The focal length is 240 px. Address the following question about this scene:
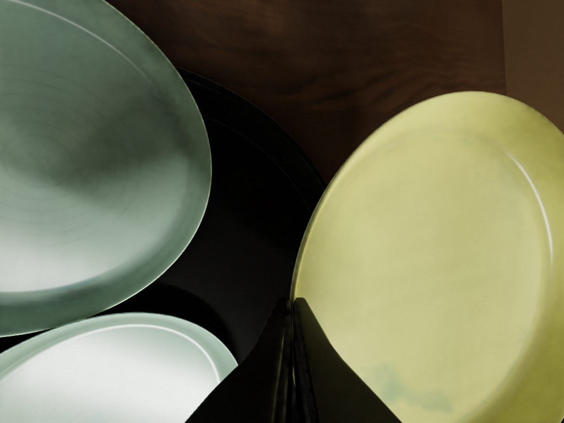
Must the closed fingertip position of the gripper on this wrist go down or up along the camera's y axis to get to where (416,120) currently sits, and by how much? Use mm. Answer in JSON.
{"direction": "up", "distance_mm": 79}

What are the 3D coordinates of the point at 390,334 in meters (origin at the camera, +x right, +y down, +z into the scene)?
(0.054, 0.061, 0.121)

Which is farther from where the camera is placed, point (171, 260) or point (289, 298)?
point (171, 260)

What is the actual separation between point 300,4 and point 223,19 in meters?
0.090

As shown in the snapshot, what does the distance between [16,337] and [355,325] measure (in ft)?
0.639

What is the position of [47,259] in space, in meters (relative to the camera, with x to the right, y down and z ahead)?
(-0.140, 0.029, 0.146)

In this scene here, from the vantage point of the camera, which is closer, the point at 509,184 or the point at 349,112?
the point at 509,184

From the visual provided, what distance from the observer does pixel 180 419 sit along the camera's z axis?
18.5 cm

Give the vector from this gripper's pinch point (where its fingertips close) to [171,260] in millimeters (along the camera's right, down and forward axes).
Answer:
(-80, -4, 74)

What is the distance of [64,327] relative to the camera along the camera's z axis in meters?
0.137

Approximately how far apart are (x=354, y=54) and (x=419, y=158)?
22.4 centimetres

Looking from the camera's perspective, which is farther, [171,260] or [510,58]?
[510,58]

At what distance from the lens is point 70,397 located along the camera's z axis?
154 mm

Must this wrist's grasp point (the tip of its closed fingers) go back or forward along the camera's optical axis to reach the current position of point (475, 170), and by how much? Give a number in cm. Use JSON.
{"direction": "forward", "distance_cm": 3.7}

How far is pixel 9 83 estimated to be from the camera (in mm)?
127

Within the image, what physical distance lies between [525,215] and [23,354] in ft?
0.999

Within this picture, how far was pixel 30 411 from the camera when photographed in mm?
145

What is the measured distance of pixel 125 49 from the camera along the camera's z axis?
0.149 metres

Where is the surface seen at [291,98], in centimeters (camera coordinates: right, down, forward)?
(0.9, -11.1, 24.0)

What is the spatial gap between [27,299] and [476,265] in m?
0.257

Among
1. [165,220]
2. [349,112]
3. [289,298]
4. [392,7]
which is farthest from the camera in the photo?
[392,7]

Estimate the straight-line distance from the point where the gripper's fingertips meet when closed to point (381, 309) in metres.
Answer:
0.052

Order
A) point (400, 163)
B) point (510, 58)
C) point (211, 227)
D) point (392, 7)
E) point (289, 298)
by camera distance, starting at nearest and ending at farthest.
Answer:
point (289, 298) → point (400, 163) → point (211, 227) → point (392, 7) → point (510, 58)

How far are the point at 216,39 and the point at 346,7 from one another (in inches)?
6.67

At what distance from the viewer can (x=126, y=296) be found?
15.6 centimetres

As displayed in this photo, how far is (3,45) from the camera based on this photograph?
0.124 m

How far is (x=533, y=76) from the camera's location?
0.448m
